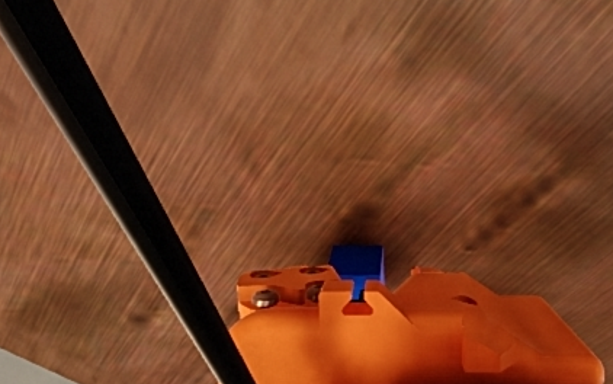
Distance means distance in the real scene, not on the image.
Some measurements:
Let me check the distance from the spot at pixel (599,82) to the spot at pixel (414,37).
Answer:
5.9 centimeters
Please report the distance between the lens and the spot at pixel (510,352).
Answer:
7.3 centimeters
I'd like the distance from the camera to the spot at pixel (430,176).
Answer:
16.7 centimeters
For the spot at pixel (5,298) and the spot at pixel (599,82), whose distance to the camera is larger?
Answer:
The spot at pixel (5,298)
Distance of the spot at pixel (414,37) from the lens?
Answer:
14.7 centimeters
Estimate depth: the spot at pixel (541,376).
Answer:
7.3 centimeters
